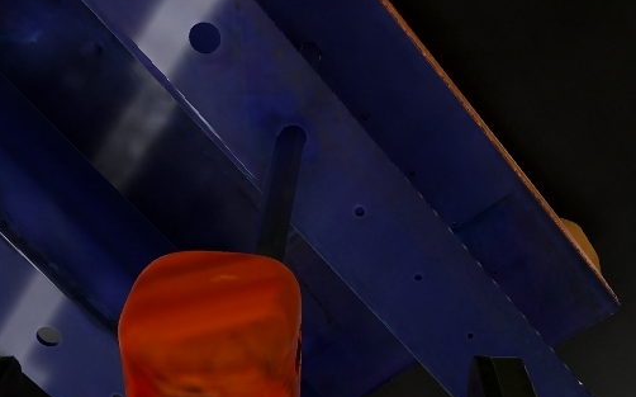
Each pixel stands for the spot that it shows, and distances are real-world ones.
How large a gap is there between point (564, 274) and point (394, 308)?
0.07 meters

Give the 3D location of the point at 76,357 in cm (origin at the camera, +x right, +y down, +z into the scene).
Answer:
(-5.3, 3.5, 19.2)

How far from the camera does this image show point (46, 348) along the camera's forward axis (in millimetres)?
191

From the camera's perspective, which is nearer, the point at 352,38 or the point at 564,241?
the point at 352,38

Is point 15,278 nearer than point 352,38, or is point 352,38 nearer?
point 15,278

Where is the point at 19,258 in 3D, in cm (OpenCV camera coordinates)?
(-6.2, 1.2, 18.1)

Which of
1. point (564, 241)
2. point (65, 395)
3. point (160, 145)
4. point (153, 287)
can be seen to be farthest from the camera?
point (160, 145)

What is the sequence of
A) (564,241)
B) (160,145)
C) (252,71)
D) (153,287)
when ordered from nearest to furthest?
(153,287), (252,71), (564,241), (160,145)

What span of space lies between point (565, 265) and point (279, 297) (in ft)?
0.56

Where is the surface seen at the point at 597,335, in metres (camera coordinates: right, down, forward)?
(0.092, 0.045, 0.291)

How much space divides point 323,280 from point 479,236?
0.06m

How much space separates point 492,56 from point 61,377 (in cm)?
14.5

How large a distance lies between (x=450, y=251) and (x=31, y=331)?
0.303ft

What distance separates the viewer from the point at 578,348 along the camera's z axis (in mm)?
293

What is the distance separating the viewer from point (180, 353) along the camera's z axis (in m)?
0.08

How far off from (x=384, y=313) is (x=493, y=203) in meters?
0.06

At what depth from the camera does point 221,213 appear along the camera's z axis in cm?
26.8

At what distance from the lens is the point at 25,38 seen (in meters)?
0.24

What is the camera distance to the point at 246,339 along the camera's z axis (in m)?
0.08

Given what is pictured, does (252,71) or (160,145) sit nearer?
(252,71)

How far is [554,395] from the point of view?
20.1 cm

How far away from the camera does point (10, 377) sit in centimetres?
10.3

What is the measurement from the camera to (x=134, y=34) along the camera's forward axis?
0.16 m
